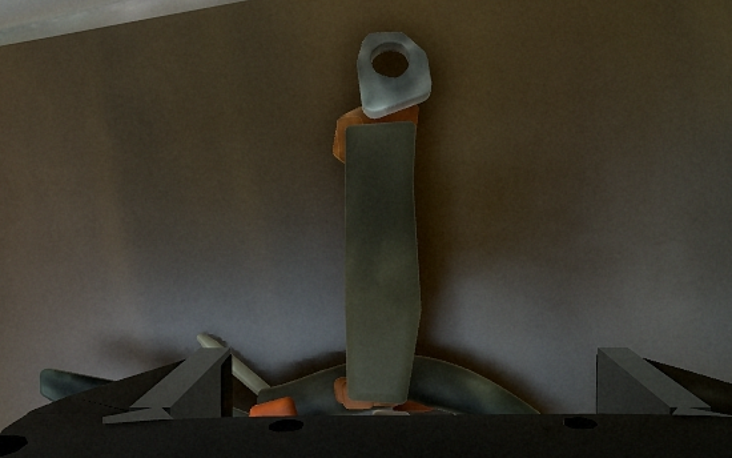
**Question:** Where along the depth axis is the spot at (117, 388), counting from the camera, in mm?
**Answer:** roughly 116 millimeters

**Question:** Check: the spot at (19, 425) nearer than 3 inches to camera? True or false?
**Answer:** false

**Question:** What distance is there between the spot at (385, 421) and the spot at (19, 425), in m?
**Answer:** roughly 0.066 meters

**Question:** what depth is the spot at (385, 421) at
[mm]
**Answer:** roughly 58 millimeters

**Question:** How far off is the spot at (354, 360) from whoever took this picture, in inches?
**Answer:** roughly 7.9 inches

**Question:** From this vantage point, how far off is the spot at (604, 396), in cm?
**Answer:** roughly 13.0 centimeters

